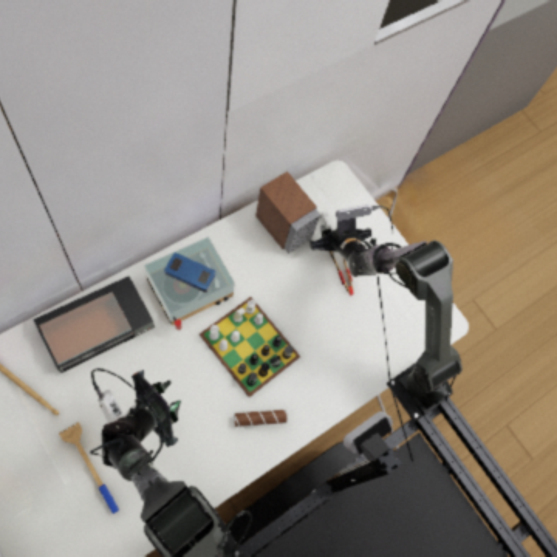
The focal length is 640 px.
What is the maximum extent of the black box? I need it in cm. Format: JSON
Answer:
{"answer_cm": 23}
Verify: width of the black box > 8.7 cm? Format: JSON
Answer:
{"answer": true}
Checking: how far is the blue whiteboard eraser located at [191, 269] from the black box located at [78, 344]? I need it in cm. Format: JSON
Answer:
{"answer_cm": 30}
